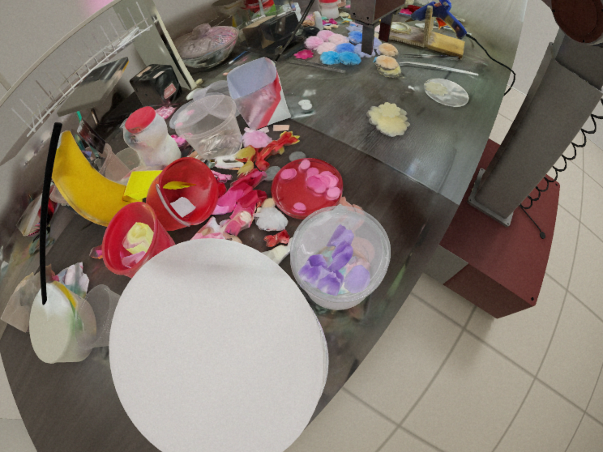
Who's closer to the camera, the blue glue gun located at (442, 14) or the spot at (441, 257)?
Looks like the blue glue gun located at (442, 14).
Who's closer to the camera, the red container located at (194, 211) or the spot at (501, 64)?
Looks like the red container located at (194, 211).
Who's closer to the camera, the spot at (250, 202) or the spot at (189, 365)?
Looks like the spot at (189, 365).
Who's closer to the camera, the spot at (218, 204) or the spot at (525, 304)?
Looks like the spot at (218, 204).
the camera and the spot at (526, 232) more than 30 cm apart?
Yes.
